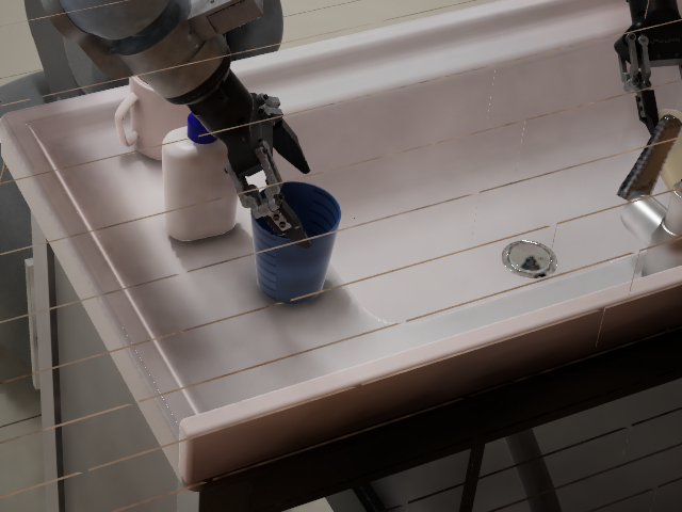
Work out whether point (160, 459) or point (599, 98) is the more distant one.
=> Comparing how far point (160, 459) and point (599, 98) are from the camera, the farther is point (599, 98).
What's the distance from my viewpoint to point (151, 149)?
=> From the lens, point (151, 149) is about 5.8 feet away.
Pick the farther one: point (435, 37) or point (155, 306).
=> Of the pair point (435, 37) and point (155, 306), the one farther out is point (435, 37).
Say the depth of point (43, 245).
=> The camera depth at point (43, 245) is 6.0 feet.
Camera distance of point (474, 483)?
=> The distance from the camera to point (474, 483) comes out to 6.1 feet.
